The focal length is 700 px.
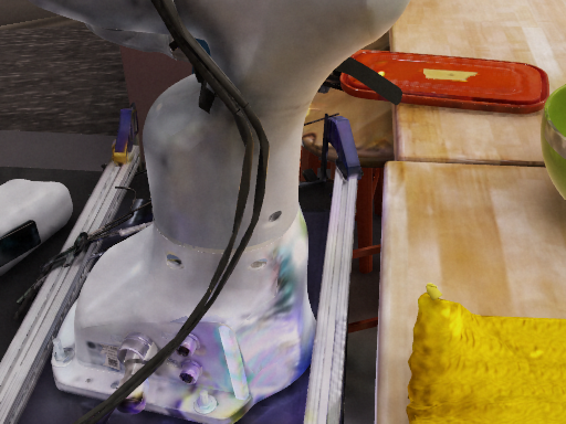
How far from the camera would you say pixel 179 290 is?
0.516 m

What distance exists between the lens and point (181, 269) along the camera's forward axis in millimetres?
507

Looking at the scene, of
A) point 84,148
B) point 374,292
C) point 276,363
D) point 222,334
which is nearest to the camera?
point 222,334

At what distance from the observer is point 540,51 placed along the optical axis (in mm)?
916

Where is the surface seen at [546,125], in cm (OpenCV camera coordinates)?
(22.0, -7.2, 58.5)

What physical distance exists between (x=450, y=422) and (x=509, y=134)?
1.427 ft

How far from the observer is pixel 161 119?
18.06 inches

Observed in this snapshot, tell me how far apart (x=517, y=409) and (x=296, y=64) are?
0.232 meters

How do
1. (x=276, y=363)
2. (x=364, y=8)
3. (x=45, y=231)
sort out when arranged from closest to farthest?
(x=364, y=8)
(x=276, y=363)
(x=45, y=231)

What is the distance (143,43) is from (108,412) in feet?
1.785

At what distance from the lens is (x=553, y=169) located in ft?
1.920

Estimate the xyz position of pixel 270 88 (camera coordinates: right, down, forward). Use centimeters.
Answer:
(-0.7, -7.2, 40.9)

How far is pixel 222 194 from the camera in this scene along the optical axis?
1.509ft

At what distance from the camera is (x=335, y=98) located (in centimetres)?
151.9

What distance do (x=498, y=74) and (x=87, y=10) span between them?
55.6cm

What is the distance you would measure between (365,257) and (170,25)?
5.462 feet

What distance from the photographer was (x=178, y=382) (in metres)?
0.562

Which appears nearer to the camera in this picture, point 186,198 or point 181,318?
point 186,198

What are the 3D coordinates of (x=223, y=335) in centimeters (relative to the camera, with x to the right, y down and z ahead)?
(-4.3, 9.0, 51.1)

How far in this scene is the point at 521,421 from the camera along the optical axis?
39.0 centimetres

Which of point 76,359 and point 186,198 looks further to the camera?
point 76,359

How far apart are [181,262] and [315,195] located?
1.214 feet

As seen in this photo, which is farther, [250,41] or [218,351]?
[218,351]
